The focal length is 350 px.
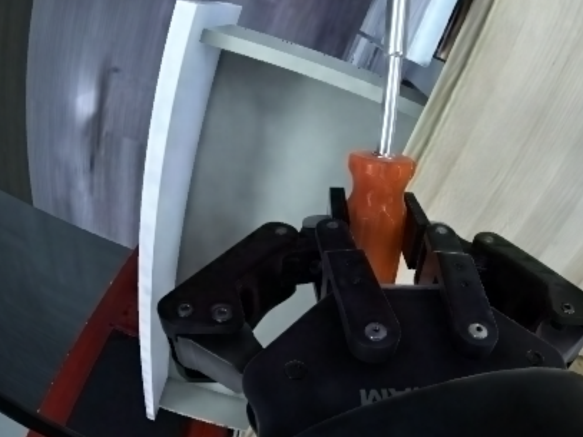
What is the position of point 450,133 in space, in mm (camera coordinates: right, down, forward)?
(101, -53, 199)

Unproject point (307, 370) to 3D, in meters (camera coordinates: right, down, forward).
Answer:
(0.003, 0.033, 0.070)

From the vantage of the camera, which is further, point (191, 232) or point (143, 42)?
point (143, 42)

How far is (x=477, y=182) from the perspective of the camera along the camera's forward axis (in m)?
0.216

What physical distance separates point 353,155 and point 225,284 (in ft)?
0.255

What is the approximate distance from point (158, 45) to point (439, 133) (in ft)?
3.466

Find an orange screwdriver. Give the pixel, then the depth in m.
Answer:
(384, 188), 0.136 m

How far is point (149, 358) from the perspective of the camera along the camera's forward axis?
465 millimetres

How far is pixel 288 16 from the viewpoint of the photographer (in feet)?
2.920

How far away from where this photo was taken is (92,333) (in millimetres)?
798

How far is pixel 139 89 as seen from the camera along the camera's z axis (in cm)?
105.3

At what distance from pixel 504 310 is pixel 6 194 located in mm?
2042

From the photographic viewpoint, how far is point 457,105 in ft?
0.618

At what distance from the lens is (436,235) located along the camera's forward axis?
0.388 ft

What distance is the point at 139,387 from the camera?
741 millimetres

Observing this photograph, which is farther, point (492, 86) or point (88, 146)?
point (88, 146)

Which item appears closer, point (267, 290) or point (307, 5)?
point (267, 290)

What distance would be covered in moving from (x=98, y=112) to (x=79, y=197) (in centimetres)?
43.0
